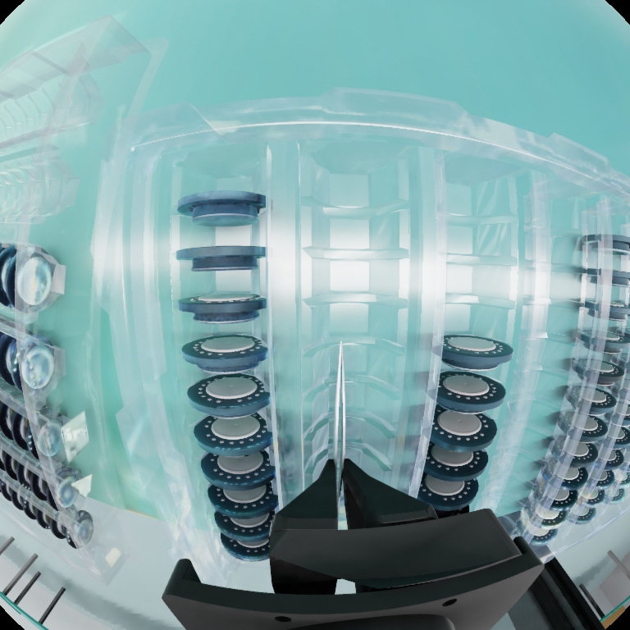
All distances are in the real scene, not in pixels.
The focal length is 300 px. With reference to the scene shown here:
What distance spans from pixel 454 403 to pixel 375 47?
0.190m

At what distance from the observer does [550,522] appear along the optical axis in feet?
0.419

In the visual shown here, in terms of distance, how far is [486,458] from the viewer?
120mm

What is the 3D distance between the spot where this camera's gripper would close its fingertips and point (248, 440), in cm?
5.9

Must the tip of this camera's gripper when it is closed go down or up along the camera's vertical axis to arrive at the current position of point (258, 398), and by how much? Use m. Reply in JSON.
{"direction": "up", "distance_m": 0.050}

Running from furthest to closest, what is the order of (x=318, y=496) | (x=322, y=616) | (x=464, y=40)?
(x=464, y=40)
(x=318, y=496)
(x=322, y=616)

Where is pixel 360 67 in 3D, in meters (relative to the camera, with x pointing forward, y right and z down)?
(0.120, 0.025, -0.134)

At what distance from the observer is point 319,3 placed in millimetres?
110

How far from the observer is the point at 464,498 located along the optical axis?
4.61 inches

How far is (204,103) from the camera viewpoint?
0.123 meters

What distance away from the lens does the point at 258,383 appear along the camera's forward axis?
13.1 centimetres

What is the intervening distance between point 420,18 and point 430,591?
0.266m

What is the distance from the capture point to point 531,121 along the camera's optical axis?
121 mm

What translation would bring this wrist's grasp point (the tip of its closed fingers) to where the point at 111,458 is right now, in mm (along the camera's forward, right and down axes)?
(12, -158, 19)

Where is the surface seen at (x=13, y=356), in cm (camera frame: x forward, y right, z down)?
(10.6, -17.6, 2.4)

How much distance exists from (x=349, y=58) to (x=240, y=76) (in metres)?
0.060

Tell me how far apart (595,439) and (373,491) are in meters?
0.152

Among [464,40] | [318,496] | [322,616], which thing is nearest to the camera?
[322,616]

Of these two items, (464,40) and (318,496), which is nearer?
(318,496)

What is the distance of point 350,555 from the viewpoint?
0.060m

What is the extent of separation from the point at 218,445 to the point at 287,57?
0.649 ft

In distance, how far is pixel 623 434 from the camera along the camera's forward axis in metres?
0.123

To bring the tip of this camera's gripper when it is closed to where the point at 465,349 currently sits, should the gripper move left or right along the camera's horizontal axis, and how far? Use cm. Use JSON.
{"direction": "right", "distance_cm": 5.0}

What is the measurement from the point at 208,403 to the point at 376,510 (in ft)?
0.240

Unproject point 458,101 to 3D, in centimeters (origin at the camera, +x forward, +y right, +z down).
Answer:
(12.2, 8.1, -12.0)

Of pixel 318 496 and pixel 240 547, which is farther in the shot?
pixel 240 547
